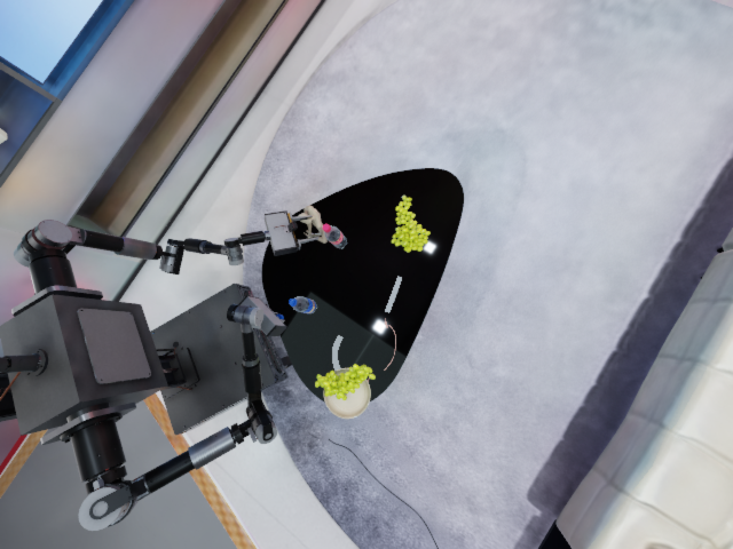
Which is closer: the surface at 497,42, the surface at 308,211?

surface at 308,211

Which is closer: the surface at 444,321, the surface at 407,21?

surface at 444,321

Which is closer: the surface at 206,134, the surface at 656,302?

surface at 656,302

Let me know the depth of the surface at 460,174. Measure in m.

1.89

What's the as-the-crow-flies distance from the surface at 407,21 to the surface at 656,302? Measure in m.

2.11

